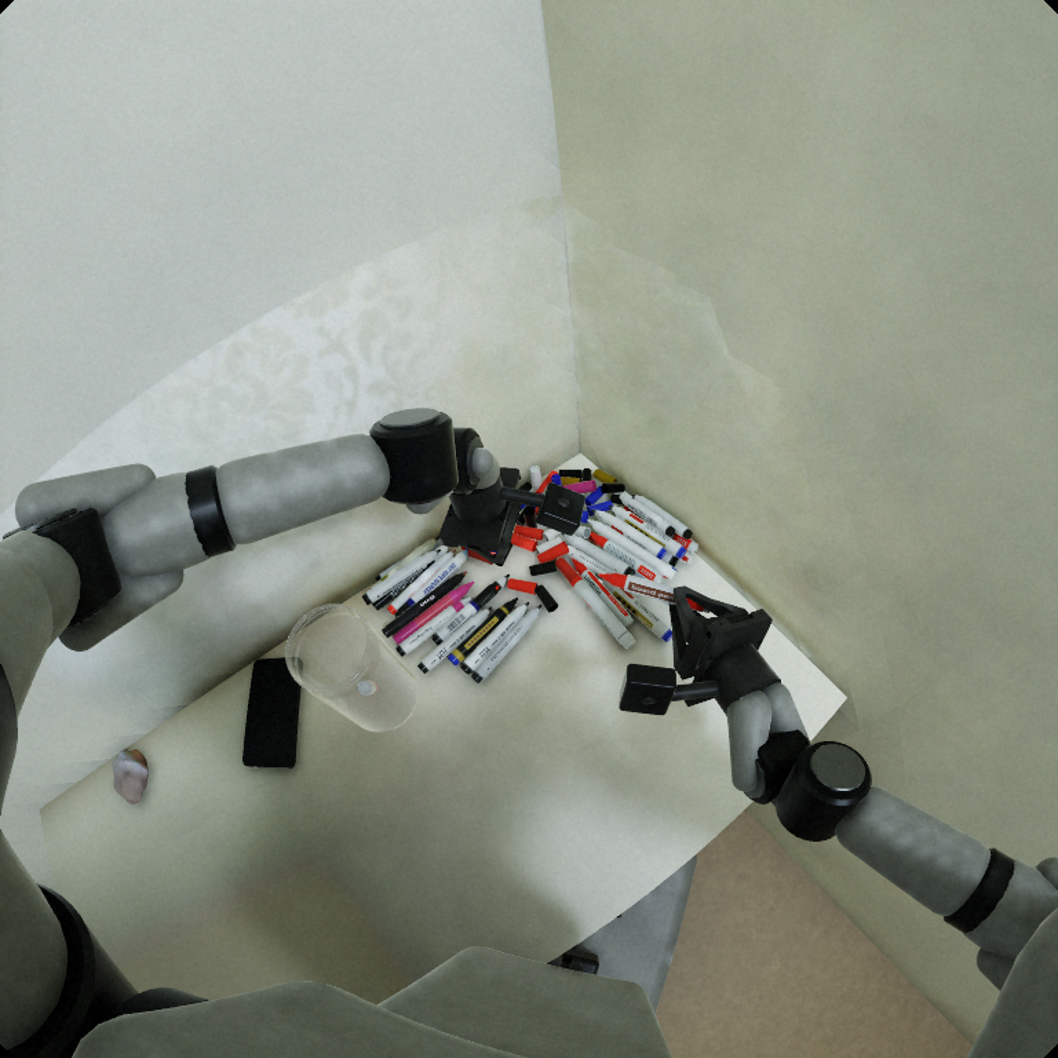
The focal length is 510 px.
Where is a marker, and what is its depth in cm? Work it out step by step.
Position in the image: (488, 661)
Edge pixels: (474, 680), (541, 605)
Size in pixels = √((541 - 474)² + (680 - 605)²) = 101 px
Real size ≈ 13.2 cm
Distance = focal length × real size / size in pixels = 510 × 13.2 / 101 = 66.7 cm
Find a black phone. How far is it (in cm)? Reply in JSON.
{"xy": [281, 699], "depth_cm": 61.9}
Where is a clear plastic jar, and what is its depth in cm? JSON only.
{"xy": [369, 686], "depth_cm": 49.2}
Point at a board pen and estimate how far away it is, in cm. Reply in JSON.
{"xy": [642, 588], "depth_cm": 50.5}
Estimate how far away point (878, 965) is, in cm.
73.2
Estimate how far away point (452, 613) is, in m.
0.667
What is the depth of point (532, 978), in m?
0.270
